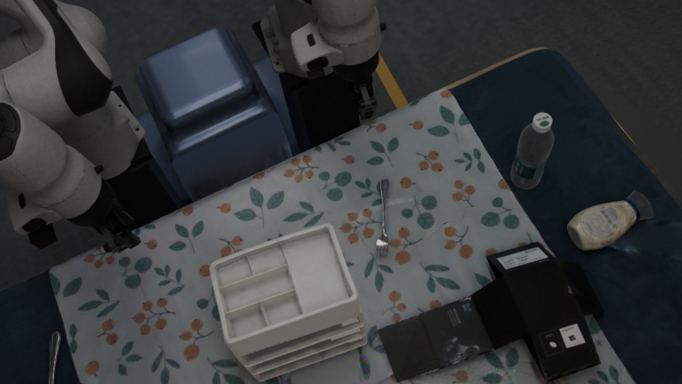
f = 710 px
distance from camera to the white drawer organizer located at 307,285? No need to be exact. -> Around 117 centimeters.
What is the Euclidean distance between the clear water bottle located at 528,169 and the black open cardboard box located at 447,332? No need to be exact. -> Around 34 centimeters.
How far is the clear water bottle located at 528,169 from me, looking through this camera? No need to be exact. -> Around 135 centimeters.
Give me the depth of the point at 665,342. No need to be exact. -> Around 128 centimeters.
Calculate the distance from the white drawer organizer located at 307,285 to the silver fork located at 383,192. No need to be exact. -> Around 34 centimeters.
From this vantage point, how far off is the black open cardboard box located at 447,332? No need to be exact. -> Around 129 centimeters.
